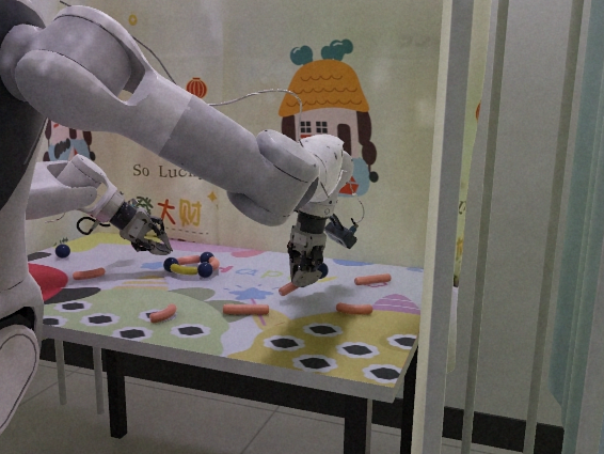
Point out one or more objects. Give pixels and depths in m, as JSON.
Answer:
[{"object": "straight pink stick", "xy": [243, 308], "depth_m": 1.149}, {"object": "pink curved stick", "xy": [360, 311], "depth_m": 1.154}]

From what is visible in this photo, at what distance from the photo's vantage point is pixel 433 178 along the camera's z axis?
74.6cm

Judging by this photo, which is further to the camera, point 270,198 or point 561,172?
point 561,172

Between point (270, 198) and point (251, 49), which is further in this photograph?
point (251, 49)

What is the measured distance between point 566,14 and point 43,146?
1.367 metres

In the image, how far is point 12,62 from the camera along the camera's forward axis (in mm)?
760

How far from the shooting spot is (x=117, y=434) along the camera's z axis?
1.851 m

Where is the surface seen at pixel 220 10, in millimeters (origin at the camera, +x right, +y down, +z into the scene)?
(-204, -542, 1543)

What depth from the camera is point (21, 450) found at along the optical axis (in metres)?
1.791

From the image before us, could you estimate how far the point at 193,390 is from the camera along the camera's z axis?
7.057ft

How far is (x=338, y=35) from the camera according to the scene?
4.779ft

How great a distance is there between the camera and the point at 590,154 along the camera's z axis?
1.211 meters

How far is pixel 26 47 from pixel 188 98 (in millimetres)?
200

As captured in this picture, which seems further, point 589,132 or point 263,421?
point 263,421

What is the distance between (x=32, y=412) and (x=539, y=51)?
1865 millimetres

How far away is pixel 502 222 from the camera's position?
66.72 inches

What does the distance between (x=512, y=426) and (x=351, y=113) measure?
3.426 ft

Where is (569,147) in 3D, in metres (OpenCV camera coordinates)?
(0.702, -0.207, 1.597)
